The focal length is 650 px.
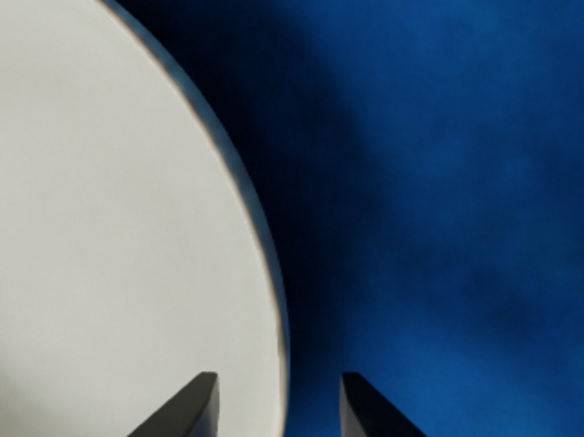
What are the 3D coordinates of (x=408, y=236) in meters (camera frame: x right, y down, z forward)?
(0.028, 0.004, 0.153)

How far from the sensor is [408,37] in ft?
0.438

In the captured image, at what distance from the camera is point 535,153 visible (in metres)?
0.132

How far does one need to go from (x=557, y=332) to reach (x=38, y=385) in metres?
0.189

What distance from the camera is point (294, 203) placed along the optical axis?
0.540 feet

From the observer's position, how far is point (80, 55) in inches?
6.87

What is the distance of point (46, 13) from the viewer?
172 millimetres

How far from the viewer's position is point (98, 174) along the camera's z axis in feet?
0.625

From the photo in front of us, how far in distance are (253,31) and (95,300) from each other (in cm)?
11.0

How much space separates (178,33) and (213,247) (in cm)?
5.9

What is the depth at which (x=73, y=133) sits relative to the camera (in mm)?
189

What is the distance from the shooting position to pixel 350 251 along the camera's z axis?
163 mm

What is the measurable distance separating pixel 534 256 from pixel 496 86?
38 millimetres

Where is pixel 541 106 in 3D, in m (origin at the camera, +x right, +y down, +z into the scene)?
(0.050, -0.022, 0.127)

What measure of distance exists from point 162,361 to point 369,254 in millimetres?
86

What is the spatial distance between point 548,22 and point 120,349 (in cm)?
16.5

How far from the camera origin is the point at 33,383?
25.0 cm

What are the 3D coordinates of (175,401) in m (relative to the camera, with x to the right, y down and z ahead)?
(-0.023, 0.035, 0.130)

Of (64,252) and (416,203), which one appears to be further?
(64,252)
